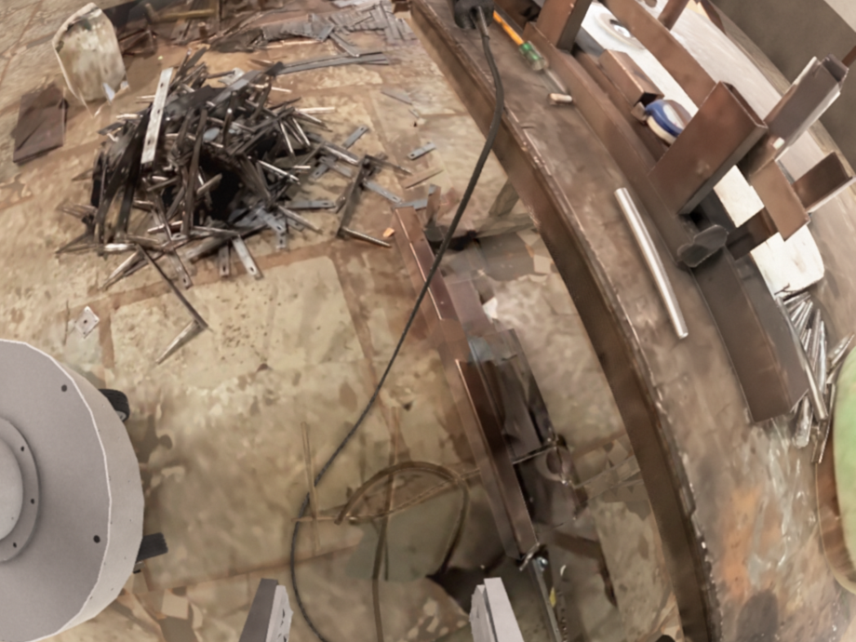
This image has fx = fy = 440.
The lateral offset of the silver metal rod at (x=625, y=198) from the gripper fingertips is 22.9 centimeters right.
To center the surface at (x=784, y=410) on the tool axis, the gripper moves 35.6 centimeters right and 5.2 centimeters down.
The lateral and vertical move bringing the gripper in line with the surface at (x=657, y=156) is 27.5 centimeters right and 14.8 centimeters up.
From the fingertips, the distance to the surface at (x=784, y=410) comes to 39.3 centimeters.
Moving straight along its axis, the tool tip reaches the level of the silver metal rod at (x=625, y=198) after 30.4 centimeters.
